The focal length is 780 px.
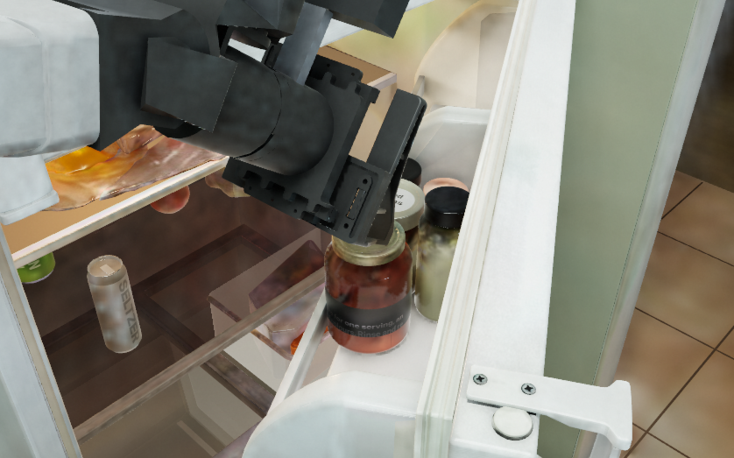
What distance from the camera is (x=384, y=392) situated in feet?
1.467

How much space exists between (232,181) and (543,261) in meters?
0.219

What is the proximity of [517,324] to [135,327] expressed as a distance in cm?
78.9

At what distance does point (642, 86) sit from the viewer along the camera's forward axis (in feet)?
3.518

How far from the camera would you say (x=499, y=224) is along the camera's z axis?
488 mm

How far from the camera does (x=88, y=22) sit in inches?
11.81

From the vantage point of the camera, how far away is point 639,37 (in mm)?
1044

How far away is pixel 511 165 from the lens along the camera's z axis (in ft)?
1.785

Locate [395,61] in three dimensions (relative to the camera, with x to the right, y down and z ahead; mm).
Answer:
(42, -244, 1135)

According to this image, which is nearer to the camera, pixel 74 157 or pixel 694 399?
pixel 74 157

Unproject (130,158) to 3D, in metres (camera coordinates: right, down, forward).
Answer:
(-0.287, -0.086, 0.944)

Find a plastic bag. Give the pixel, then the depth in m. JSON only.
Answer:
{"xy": [168, 158], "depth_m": 0.938}

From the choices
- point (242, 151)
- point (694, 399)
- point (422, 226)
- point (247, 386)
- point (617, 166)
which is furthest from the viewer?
point (694, 399)

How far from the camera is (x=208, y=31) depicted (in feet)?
1.228

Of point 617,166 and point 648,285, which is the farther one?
point 648,285

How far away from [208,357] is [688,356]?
127.2cm

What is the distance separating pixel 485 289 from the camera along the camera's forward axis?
1.439ft

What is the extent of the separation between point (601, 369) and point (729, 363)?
26.08 inches
